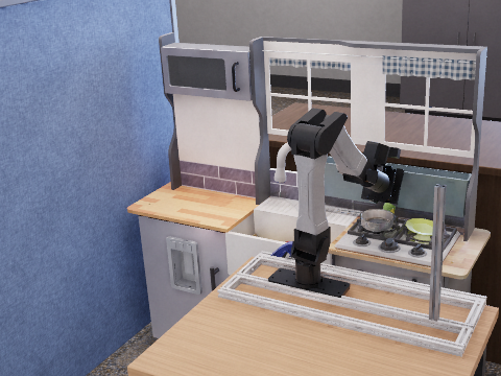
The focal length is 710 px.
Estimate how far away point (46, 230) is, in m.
2.081
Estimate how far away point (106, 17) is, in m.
2.176
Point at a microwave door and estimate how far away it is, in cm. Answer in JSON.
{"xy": [228, 67], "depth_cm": 217.7}
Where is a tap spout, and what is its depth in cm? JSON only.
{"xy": [280, 160], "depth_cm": 207.2}
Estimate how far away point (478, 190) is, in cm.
214.5
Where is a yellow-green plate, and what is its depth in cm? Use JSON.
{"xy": [422, 228], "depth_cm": 199.1}
